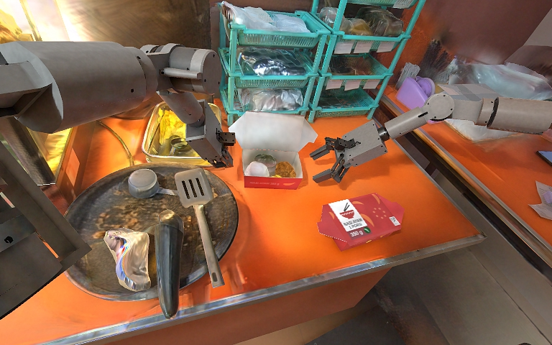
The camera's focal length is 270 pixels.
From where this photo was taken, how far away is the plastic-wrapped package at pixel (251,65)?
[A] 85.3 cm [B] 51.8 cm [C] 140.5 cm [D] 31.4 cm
[A]
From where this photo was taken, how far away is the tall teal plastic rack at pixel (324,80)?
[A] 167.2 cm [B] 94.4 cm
[B]
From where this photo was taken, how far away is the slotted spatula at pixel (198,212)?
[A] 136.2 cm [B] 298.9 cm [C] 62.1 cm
[C]
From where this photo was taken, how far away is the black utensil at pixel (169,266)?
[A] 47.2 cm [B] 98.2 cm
[A]
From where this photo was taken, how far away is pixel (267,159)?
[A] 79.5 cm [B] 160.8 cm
[A]
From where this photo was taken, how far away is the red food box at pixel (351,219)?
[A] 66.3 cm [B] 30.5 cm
[A]
